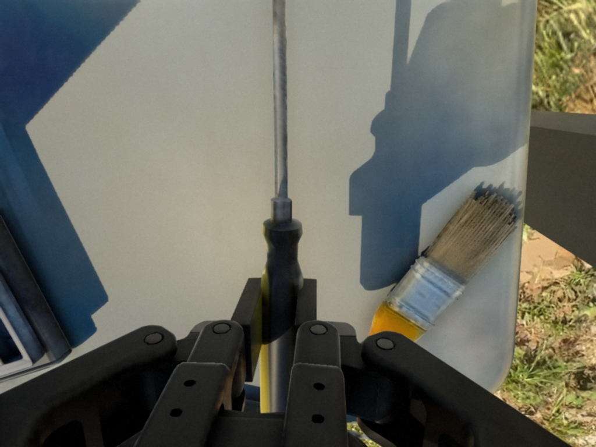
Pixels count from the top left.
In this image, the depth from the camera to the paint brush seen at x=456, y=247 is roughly 19.2 cm.
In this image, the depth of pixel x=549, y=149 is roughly 47.7 cm.
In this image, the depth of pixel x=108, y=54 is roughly 18.6 cm.
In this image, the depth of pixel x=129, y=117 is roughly 19.4 cm.
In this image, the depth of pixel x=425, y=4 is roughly 17.3 cm.
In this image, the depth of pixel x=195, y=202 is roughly 20.4 cm.
